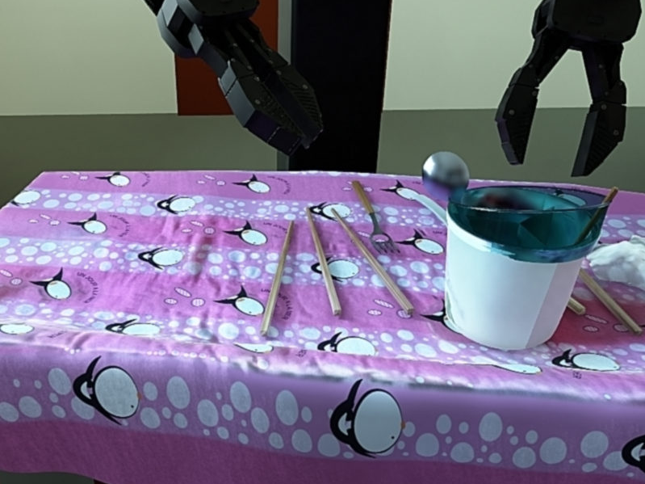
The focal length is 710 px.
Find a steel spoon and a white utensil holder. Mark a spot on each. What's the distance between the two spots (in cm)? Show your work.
Steel spoon: pixel (447, 181), depth ≈ 61.8 cm
White utensil holder: pixel (540, 261), depth ≈ 56.1 cm
Offset across the image ≈ 8.9 cm
Depth offset = 61.8 − 56.1 = 5.7 cm
Straight-line distance = √(offset across the image² + depth offset²) = √(8.9² + 5.7²) = 10.6 cm
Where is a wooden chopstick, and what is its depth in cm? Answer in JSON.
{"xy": [369, 257], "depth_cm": 76.7}
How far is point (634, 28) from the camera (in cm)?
66.5
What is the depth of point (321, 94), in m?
1.112
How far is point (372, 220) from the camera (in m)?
0.846
